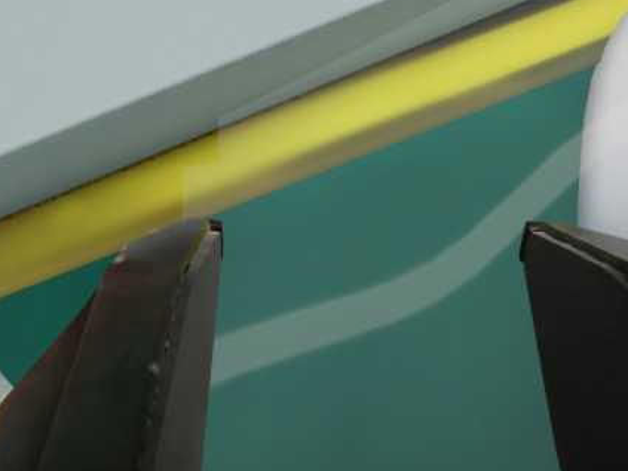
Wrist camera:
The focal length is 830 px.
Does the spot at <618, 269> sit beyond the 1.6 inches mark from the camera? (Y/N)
Y

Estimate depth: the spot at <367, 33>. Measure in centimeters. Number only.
18.8

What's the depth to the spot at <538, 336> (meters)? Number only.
0.102

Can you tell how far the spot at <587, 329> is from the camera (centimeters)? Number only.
8.6

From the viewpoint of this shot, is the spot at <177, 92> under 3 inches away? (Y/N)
N

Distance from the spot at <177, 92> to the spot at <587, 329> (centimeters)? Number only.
11.3

